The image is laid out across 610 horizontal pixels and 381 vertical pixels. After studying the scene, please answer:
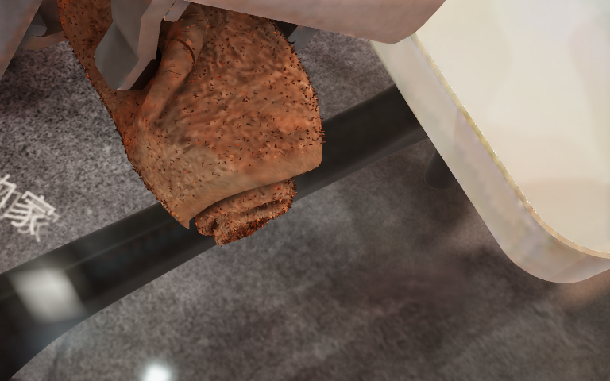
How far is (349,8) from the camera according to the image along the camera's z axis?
0.24 metres

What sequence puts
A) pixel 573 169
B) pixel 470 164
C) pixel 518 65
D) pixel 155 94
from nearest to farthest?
1. pixel 155 94
2. pixel 470 164
3. pixel 573 169
4. pixel 518 65

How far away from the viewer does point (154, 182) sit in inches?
9.00

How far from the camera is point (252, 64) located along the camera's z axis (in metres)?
0.23

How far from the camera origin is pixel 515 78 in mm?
488

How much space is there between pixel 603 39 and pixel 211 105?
0.41m

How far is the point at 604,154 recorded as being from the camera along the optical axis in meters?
0.47

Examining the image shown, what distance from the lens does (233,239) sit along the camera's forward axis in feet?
0.80

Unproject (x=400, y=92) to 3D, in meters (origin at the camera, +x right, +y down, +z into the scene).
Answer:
(0.069, -0.070, 0.465)

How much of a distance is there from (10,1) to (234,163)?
108mm

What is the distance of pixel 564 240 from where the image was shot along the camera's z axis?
1.158 ft

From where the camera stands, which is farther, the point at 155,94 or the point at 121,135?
the point at 121,135

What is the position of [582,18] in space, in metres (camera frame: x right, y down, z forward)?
(0.222, -0.138, 0.520)

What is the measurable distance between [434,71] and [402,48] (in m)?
0.04

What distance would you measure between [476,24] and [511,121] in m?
0.09

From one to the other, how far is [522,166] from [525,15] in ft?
0.45

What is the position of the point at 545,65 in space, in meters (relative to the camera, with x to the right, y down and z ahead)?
(0.183, -0.095, 0.496)

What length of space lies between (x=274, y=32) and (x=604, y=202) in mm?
311

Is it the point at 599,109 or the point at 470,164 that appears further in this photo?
the point at 599,109

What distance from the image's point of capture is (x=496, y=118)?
47.1 centimetres

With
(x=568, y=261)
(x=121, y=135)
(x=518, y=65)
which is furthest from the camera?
(x=518, y=65)

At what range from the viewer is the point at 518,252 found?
1.320ft

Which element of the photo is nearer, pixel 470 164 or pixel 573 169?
pixel 470 164
